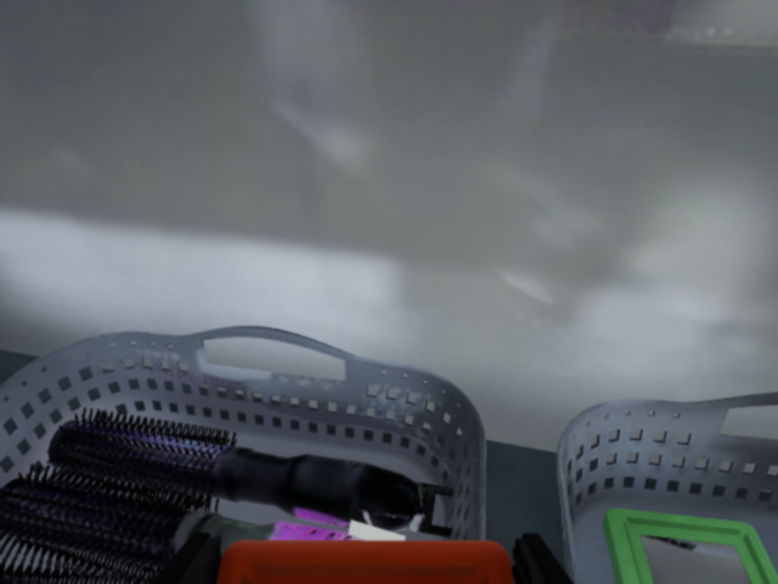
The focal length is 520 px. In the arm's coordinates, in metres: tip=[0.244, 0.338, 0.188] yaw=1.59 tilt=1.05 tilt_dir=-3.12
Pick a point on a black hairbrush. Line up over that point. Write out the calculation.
Black hairbrush: pixel (9, 577)
Spot straight below the gripper: below the image
Offset right in the image ~ -0.156 m
Offset up in the image ~ 0.036 m
Image right, in the arm's axes = (cos(yaw), sin(yaw)) = (cos(1.59), sin(1.59)) = (-0.019, 1.000)
Image up, in the arm's axes = (-sin(yaw), cos(yaw)) = (-1.000, -0.019)
Move = offset right * image right + offset up * image up = -0.156 * (-0.019, 1.000) + 0.036 * (-1.000, -0.019) = (-0.033, -0.157) m
Goal = tip + move = (0.244, 0.338) + (-0.033, -0.157) = (0.211, 0.181) m
Length of the move = sqrt((-0.033)**2 + (-0.157)**2) = 0.160 m
Lined up to begin with (within 0.02 m)? 0.160 >= 0.02, so no
